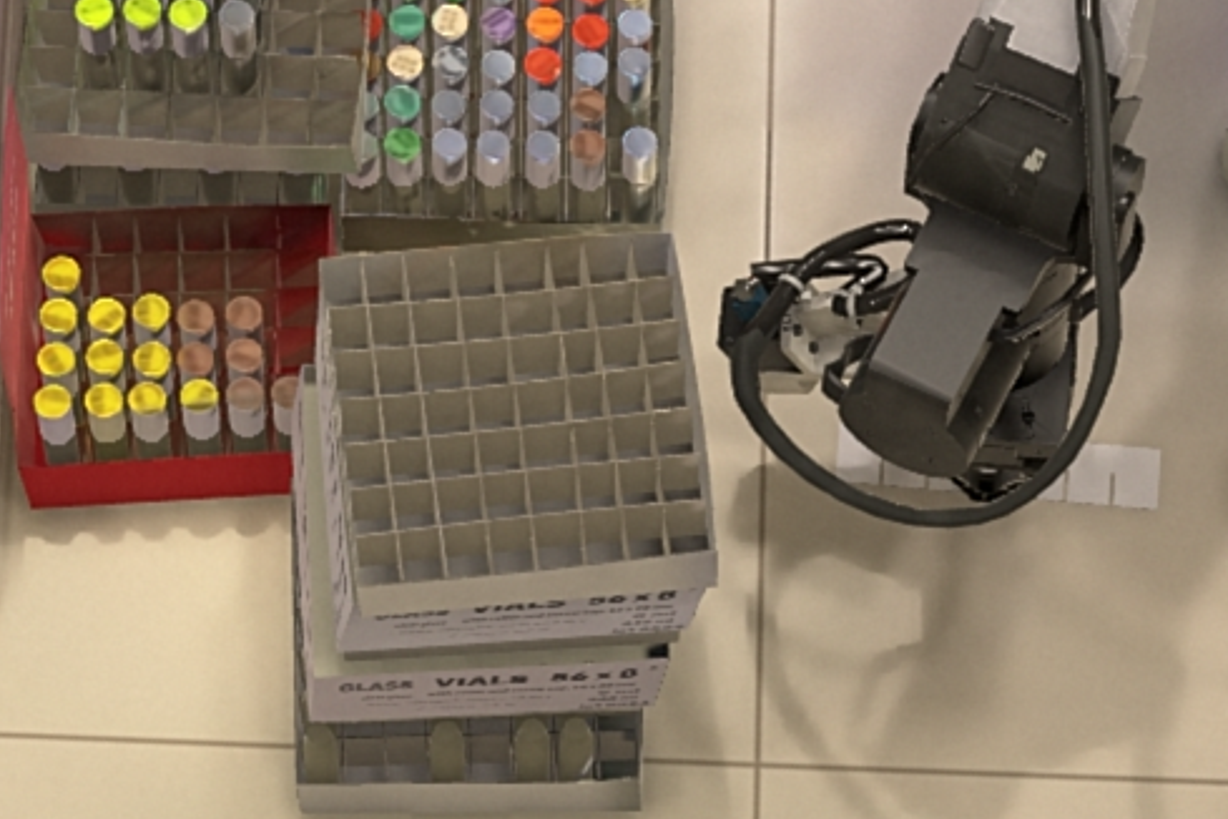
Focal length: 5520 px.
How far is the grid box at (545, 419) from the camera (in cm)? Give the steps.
Actual span ≈ 14.5 cm
Opposite edges: (339, 438), (700, 405)
Apparent span = √((700 - 339)² + (438 - 405)²) = 363 px
Distance = focal length · actual span / apparent span = 5520 · 14.5 / 363 = 220.5 cm
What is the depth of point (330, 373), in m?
2.23
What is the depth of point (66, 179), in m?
2.45
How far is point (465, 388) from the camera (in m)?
2.20
